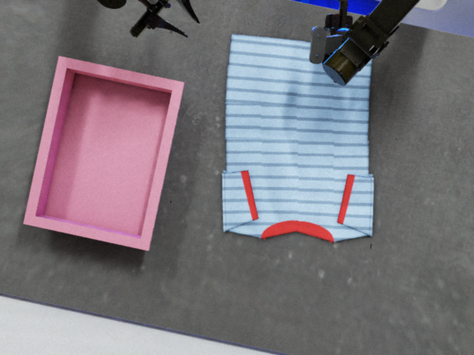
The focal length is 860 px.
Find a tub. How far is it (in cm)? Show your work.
Pixel: (105, 107)
Edge pixels: (86, 237), (121, 69)
Size in the image = √((121 − 86)² + (237 − 69)²) = 172 px
Actual size ≈ 36.9 cm
Distance = focal length × actual size ÷ size in the image = 860 × 36.9 ÷ 172 = 184.5 cm
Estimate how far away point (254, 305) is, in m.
1.919
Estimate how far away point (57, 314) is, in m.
1.850
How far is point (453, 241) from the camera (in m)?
1.908
